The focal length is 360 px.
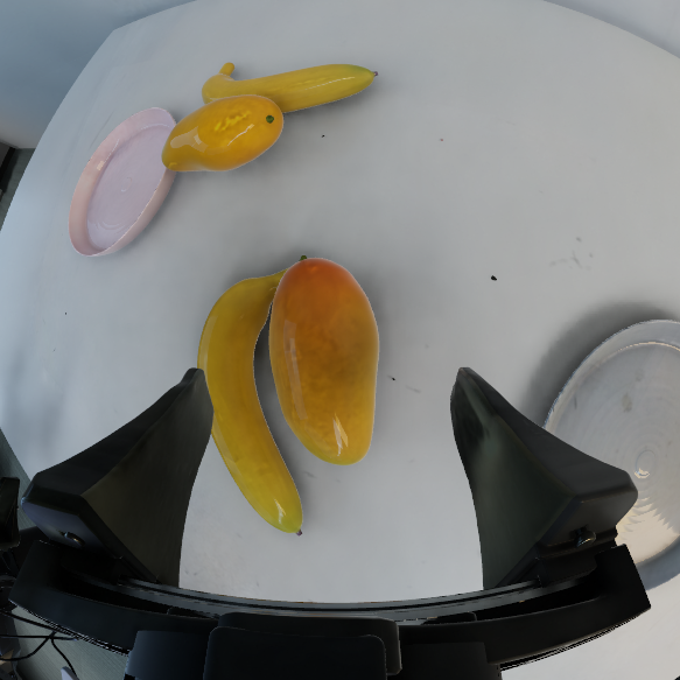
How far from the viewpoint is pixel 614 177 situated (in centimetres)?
18.9

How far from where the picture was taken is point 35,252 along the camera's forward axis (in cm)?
39.4

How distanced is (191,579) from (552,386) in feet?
1.10

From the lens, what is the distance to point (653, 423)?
16.6cm

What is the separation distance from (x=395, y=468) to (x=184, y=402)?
157 mm

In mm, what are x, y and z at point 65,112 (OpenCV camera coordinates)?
(-522, -442, 443)

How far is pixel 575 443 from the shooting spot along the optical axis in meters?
0.18

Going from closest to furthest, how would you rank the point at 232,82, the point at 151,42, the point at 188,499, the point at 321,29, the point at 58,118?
the point at 188,499
the point at 232,82
the point at 321,29
the point at 151,42
the point at 58,118

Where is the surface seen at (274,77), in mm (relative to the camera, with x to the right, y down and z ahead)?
(-54, -219, 239)

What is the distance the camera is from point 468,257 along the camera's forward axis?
218mm

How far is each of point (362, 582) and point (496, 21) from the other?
0.50m

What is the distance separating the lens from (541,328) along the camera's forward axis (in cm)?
20.0

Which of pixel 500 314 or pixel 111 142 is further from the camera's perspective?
pixel 111 142

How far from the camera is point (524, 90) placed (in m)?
0.21

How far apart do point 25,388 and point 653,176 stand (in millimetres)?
743

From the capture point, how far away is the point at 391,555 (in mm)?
212
